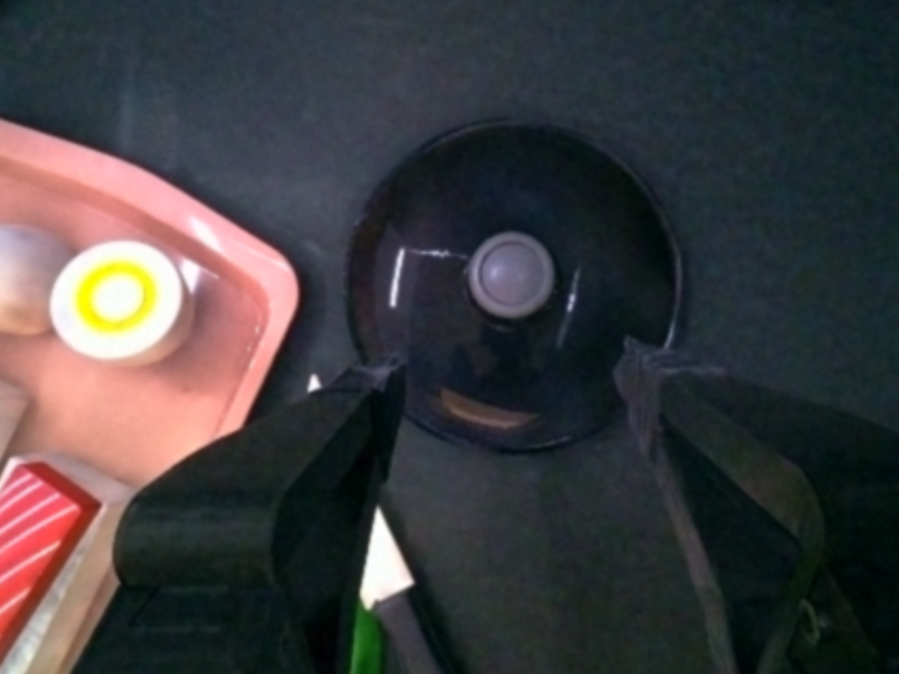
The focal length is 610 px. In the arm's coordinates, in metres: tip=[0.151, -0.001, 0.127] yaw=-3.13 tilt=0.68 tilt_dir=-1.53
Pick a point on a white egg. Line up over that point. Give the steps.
White egg: pixel (146, 300)
Going straight down, the gripper lands at: (508, 368)
Gap right in the picture ≈ -0.113 m
Gap up in the picture ≈ 0.025 m
Picture right, in the arm's axes = (cos(yaw), sin(yaw)) = (cos(-3.13), sin(-3.13)) = (-1.000, -0.012)
Picture up, in the arm's axes = (-sin(yaw), cos(yaw)) = (0.012, -1.000)
Move = gap right · picture right + gap up · picture up = -0.113 · (-1.000, -0.012) + 0.025 · (0.012, -1.000) = (0.113, -0.024) m
Target = tip + move = (0.151, -0.001) + (0.113, -0.024) = (0.264, -0.025) m
Length of the move = √(0.113² + (-0.024)²) = 0.116 m
Lined up before the move (within 0.02 m)? 0.116 ≥ 0.02, so no
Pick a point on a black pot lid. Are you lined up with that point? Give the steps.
Black pot lid: pixel (529, 209)
Going straight down, the gripper lands at: (508, 368)
Gap right in the picture ≈ 0.009 m
Gap up in the picture ≈ 0.053 m
Picture right, in the arm's axes = (cos(yaw), sin(yaw)) = (cos(-3.13), sin(-3.13)) = (-1.000, -0.012)
Picture up, in the arm's axes = (-sin(yaw), cos(yaw)) = (0.012, -1.000)
Move = gap right · picture right + gap up · picture up = 0.009 · (-1.000, -0.012) + 0.053 · (0.012, -1.000) = (-0.008, -0.053) m
Target = tip + move = (0.151, -0.001) + (-0.008, -0.053) = (0.143, -0.054) m
Length of the move = √((-0.008)² + (-0.053)²) = 0.054 m
Lined up (within 0.02 m)? 0.054 ≥ 0.02, so no
